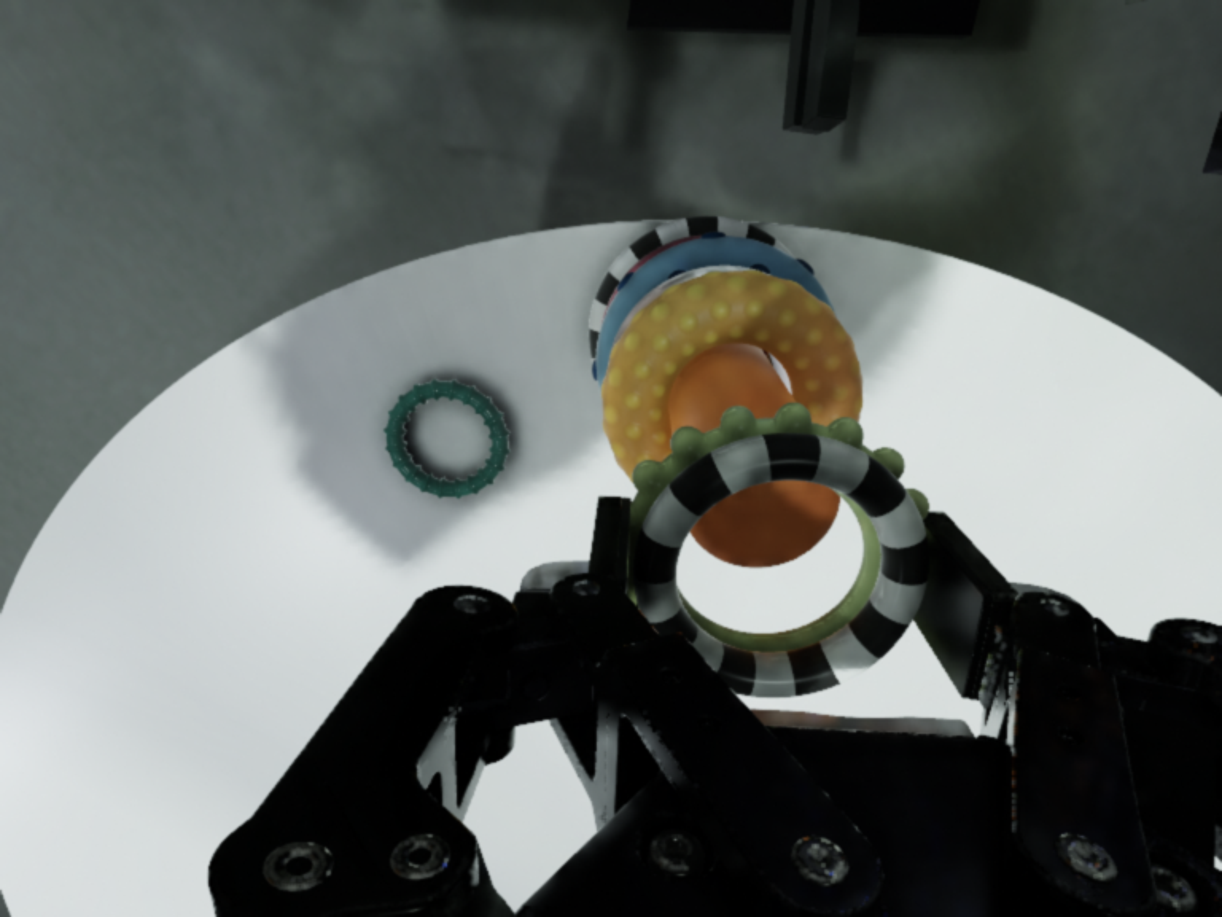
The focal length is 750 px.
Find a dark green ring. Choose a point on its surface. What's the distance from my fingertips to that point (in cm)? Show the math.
Where the fingertips would meet: at (763, 537), depth: about 17.1 cm
Dark green ring: at (439, 390), depth: about 35.8 cm
Forward = object depth - fingertip depth = 35.8 - 17.1 = 18.7 cm
Right of the fingertips: about -11.7 cm
Down from the fingertips: about -5.1 cm
Total distance = sqrt(forward^2 + right^2 + down^2) = sqrt(18.7^2 + (-11.7)^2 + (-5.1)^2) = 22.6 cm
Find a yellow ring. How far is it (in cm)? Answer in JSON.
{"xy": [750, 320], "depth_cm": 23.2}
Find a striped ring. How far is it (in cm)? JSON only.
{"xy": [863, 473], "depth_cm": 14.0}
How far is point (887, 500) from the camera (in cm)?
14.2
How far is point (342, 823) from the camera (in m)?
0.076
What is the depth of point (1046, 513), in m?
0.384
